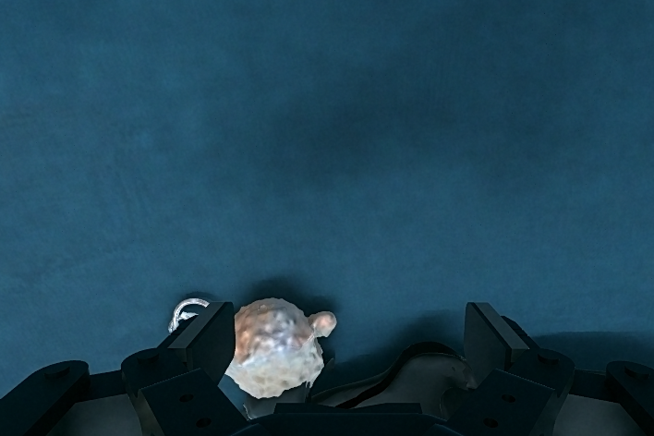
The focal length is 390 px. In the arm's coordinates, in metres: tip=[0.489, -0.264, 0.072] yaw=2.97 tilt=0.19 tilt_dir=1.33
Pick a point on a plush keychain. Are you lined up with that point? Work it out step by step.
Plush keychain: at (266, 338)
Where the gripper would land: (352, 229)
Offset right in the image ≈ -0.047 m
Offset up in the image ≈ -0.047 m
Image right, in the arm's axes = (cos(yaw), sin(yaw)) = (cos(2.97), sin(2.97)) = (-0.985, 0.171)
Image up, in the arm's axes = (-sin(yaw), cos(yaw)) = (-0.171, -0.985)
Move = offset right × image right + offset up × image up = -0.047 × (-0.985, 0.171) + (-0.047) × (-0.171, -0.985) = (0.054, 0.038) m
Goal = tip + move = (0.489, -0.264) + (0.054, 0.038) = (0.543, -0.226) m
Length of the move = √(0.054² + 0.038²) = 0.066 m
Lined up (within 0.02 m)? 0.066 ≥ 0.02, so no
